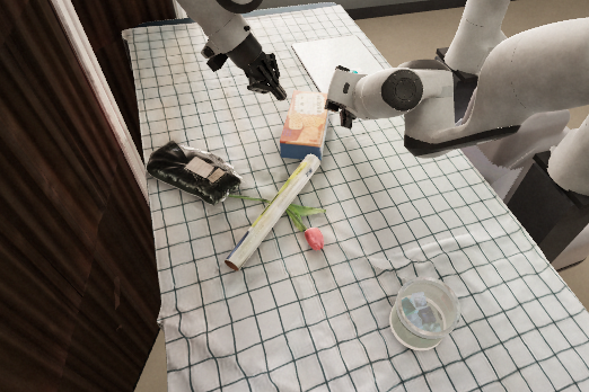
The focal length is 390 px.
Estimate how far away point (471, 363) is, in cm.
64.9
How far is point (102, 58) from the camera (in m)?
1.327
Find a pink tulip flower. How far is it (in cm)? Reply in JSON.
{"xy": [309, 234], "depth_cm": 75.4}
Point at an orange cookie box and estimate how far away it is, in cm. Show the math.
Pixel: (296, 142)
Edge pixels: (285, 122), (327, 129)
Apparent span = sqrt((327 - 285)^2 + (129 - 122)^2) = 43 px
True span: about 9.8 cm
Distance from the camera = focal length * true span / apparent span = 390 * 9.8 / 43 = 88.9 cm
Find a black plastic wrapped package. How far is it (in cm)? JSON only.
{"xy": [213, 184], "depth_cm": 81.8}
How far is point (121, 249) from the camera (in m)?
1.032
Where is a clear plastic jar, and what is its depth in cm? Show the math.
Pixel: (409, 340)
Edge pixels: (389, 316), (433, 347)
Apparent span = sqrt((433 - 389)^2 + (347 - 316)^2) = 54 px
True span: about 8.4 cm
Distance from the camera = focal length * true span / apparent span = 390 * 8.4 / 54 = 60.7 cm
